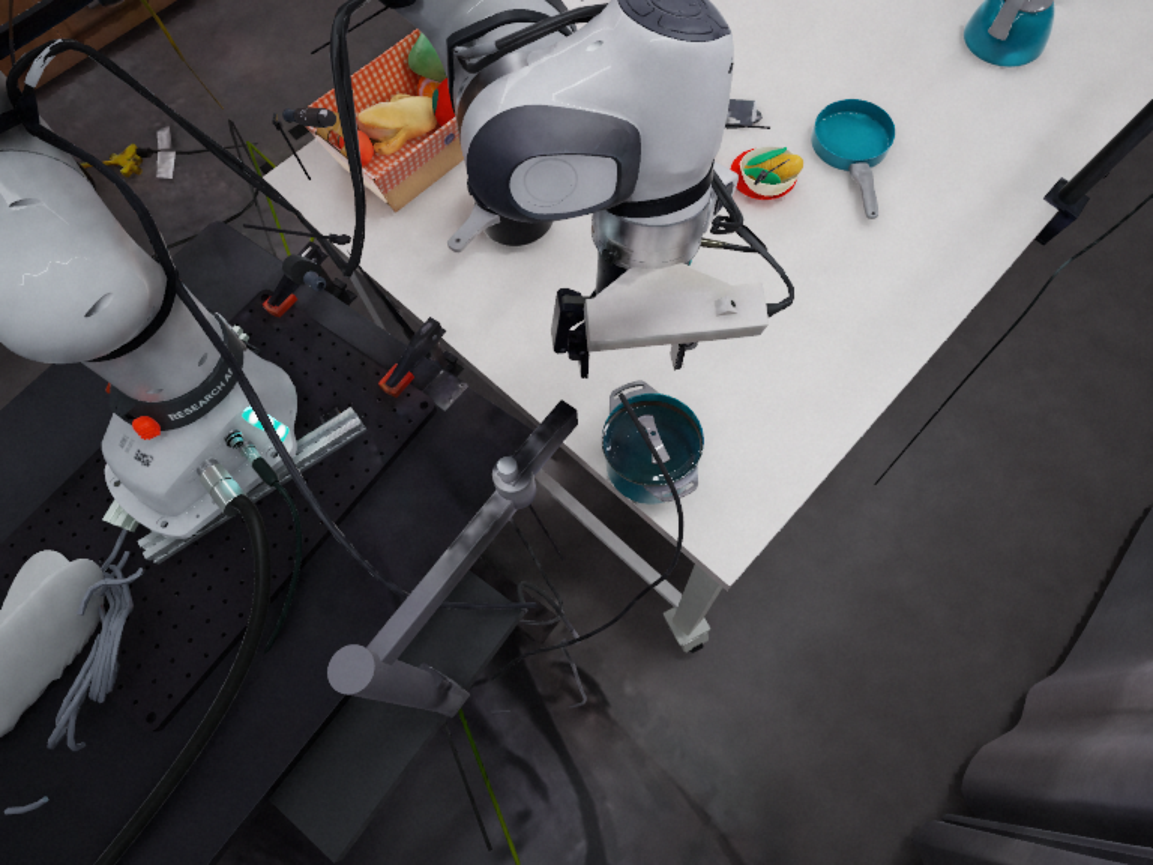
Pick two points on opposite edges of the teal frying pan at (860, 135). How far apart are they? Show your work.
Physical size ≈ 9.6 cm
Edges: (812, 147), (879, 162)
Size in pixels = √((879 − 812)² + (162 − 147)²) = 69 px
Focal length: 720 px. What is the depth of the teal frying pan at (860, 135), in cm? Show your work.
Distance from the camera = focal length × physical size / size in pixels = 720 × 9.6 / 69 = 100.2 cm
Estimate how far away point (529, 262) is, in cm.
101.2
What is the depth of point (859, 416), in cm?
89.1
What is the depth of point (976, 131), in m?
1.062
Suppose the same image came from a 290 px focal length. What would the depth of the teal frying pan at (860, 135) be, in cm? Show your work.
Distance from the camera = focal length × physical size / size in pixels = 290 × 9.6 / 69 = 40.3 cm
